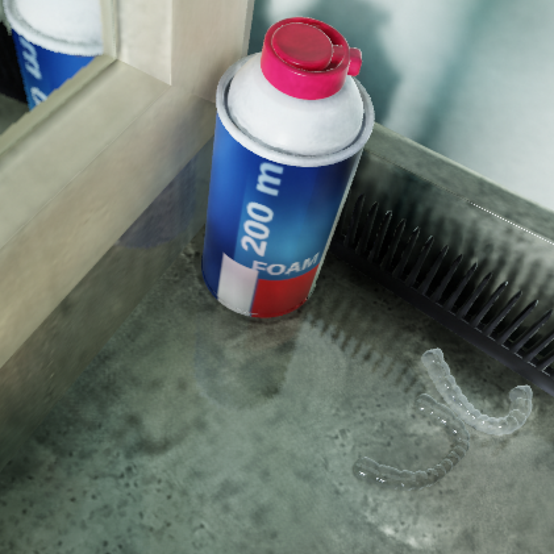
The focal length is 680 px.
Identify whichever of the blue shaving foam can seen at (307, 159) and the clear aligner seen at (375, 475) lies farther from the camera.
The clear aligner.

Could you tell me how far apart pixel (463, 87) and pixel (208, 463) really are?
8.0 in.

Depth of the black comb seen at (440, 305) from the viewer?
13.9 in.

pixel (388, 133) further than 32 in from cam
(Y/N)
N.

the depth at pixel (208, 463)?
12.0 in.

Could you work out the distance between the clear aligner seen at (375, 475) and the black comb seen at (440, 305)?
3.8 in.

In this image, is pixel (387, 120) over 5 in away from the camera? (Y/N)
Y.

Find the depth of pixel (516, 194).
12.8 in.

